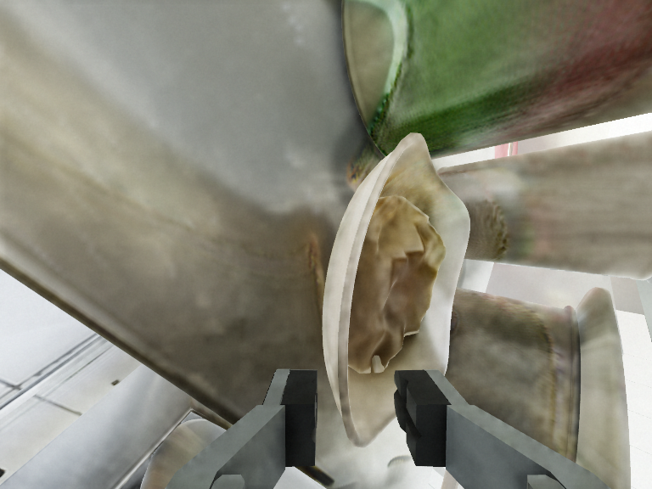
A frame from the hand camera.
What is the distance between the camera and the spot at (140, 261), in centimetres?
Its depth is about 6.5 centimetres.
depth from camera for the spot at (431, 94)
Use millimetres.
I'd estimate 102 millimetres.
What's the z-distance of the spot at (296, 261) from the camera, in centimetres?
Roughly 10.7 centimetres.
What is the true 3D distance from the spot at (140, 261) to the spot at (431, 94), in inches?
I'd say 5.8 inches.
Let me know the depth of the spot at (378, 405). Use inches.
I'd say 4.6 inches.
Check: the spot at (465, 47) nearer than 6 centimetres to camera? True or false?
False.
